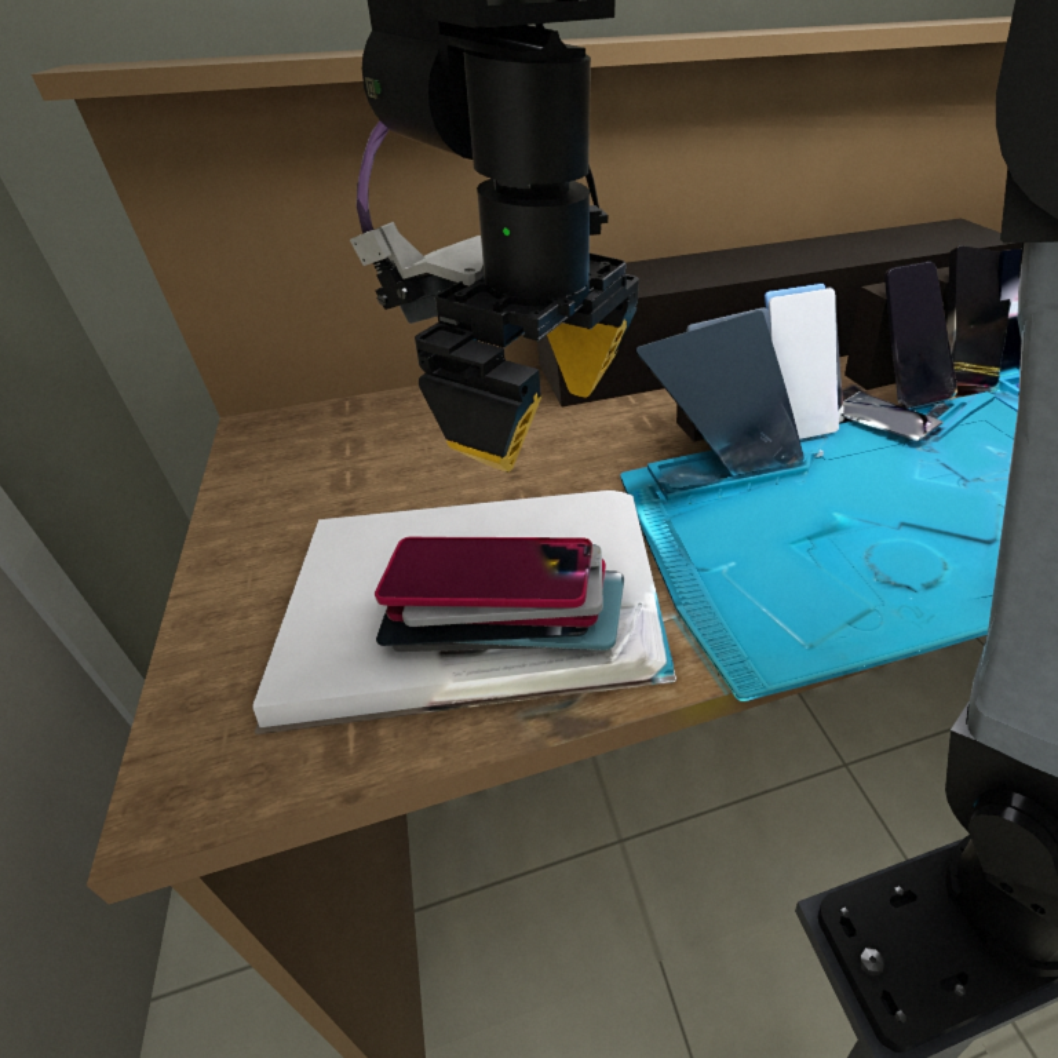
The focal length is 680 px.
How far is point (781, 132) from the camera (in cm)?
82.1
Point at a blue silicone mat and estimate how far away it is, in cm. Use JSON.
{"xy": [831, 568], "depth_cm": 57.3}
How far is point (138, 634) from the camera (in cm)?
138.4
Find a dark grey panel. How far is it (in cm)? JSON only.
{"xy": [740, 376], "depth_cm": 66.9}
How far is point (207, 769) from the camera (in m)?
0.443
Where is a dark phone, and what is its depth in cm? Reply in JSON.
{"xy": [933, 382], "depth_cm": 76.3}
